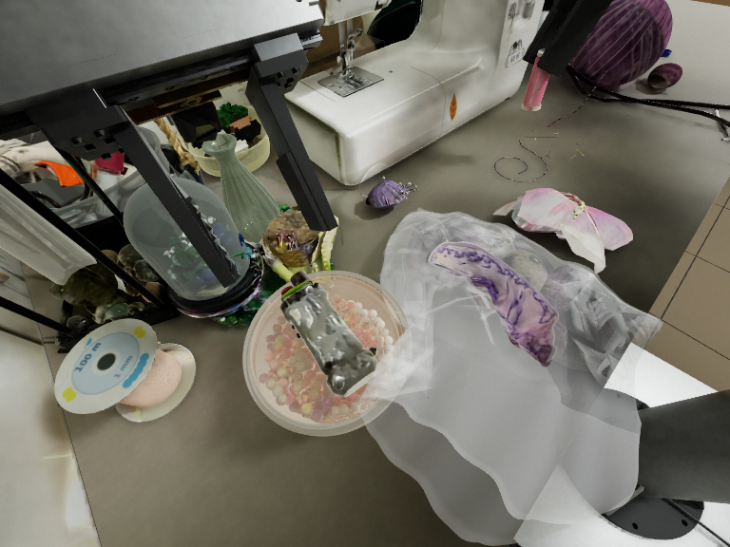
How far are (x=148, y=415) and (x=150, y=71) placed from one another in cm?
24.7

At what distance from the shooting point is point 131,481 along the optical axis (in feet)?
0.696

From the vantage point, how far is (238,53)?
13.2 centimetres

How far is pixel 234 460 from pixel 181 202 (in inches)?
7.63

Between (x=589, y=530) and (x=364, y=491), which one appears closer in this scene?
(x=364, y=491)

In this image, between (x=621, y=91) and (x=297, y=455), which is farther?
(x=621, y=91)

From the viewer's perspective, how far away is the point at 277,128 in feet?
0.487

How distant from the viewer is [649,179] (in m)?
0.377

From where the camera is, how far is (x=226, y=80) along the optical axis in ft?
0.472

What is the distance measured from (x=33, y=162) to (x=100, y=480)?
301mm

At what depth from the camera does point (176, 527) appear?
0.197 meters

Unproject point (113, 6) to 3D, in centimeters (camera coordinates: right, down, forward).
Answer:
(-9.2, -9.8, 10.6)

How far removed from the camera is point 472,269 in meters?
0.239

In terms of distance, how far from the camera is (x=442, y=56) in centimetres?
42.2

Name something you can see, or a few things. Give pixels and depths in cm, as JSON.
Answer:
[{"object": "black cable", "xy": [708, 115], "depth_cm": 43.3}, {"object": "pink thread spool", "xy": [541, 78], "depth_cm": 32.5}, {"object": "white sheer bag", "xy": [494, 332], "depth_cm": 19.4}, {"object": "brown round pincushion", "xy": [291, 253], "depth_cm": 27.6}]

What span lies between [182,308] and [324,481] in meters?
0.190

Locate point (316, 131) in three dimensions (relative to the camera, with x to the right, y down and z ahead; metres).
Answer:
(-0.061, -0.177, 0.360)

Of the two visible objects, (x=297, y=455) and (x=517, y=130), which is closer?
(x=297, y=455)
